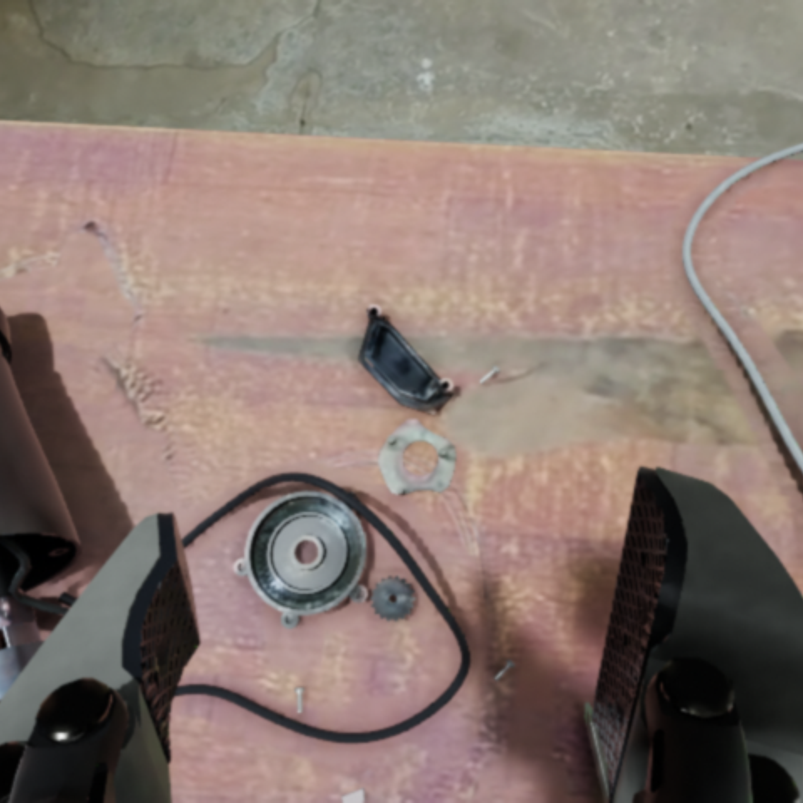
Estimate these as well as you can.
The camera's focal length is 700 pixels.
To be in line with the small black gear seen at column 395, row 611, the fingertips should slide 16mm to the left.
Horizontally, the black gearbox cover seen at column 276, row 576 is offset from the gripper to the left.
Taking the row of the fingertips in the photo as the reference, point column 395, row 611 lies below it.
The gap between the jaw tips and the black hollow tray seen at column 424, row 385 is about 224mm.
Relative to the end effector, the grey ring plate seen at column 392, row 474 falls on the left.
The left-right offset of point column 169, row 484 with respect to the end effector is 132mm to the left.
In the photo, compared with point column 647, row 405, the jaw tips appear lower.
